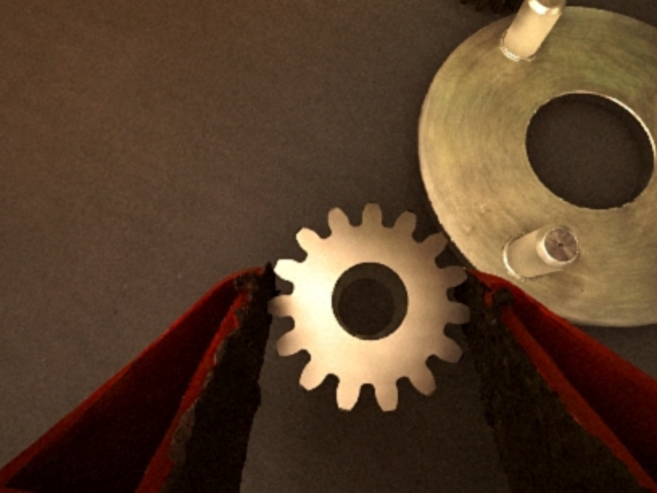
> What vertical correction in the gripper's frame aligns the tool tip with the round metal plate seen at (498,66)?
up by 2.2 inches
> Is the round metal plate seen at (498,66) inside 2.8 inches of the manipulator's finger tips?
no
